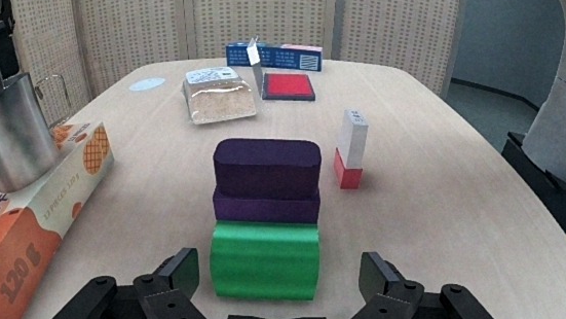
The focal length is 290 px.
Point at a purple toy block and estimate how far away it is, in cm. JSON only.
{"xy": [269, 175], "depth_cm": 15.3}
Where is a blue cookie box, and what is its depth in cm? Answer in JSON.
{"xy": [294, 52], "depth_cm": 55.0}
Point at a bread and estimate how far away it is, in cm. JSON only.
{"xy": [206, 97], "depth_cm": 33.7}
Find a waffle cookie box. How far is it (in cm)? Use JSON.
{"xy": [6, 266], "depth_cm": 13.1}
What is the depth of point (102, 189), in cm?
25.3
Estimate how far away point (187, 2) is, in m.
0.81
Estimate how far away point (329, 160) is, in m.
0.30
